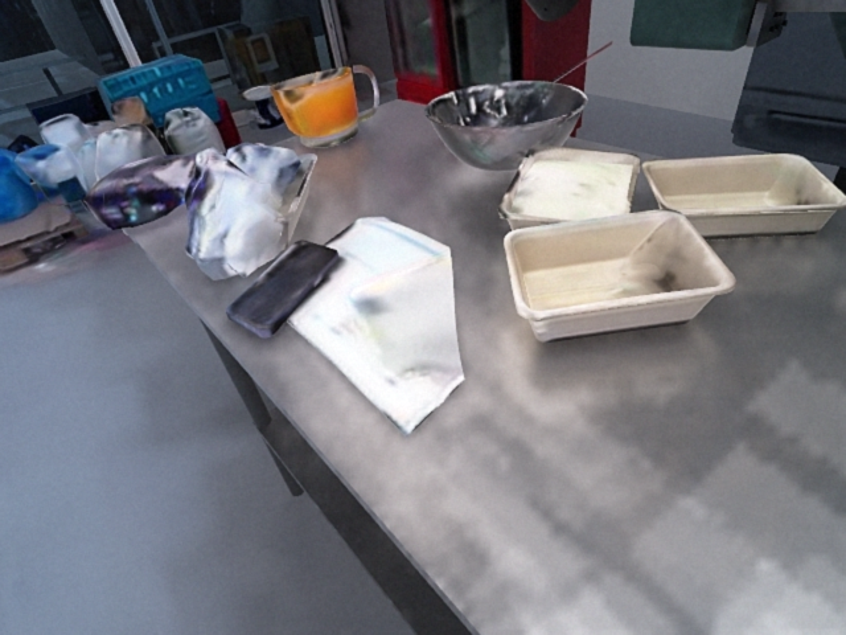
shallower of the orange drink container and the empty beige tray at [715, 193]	The empty beige tray.
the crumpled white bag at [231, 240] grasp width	10.4cm.
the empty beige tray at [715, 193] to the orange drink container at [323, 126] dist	62.3cm.
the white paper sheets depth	50.6cm.
